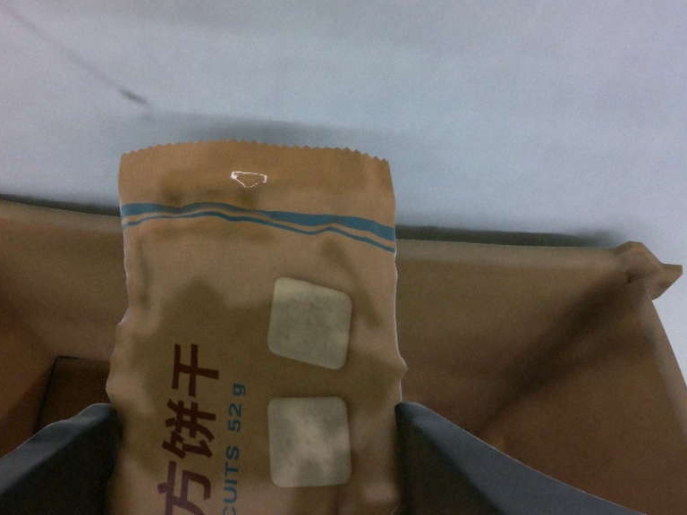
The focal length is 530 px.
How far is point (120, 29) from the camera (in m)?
0.132
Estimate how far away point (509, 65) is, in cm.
13.7
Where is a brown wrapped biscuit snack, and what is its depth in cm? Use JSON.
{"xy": [235, 321], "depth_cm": 10.0}
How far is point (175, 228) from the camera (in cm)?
10.7
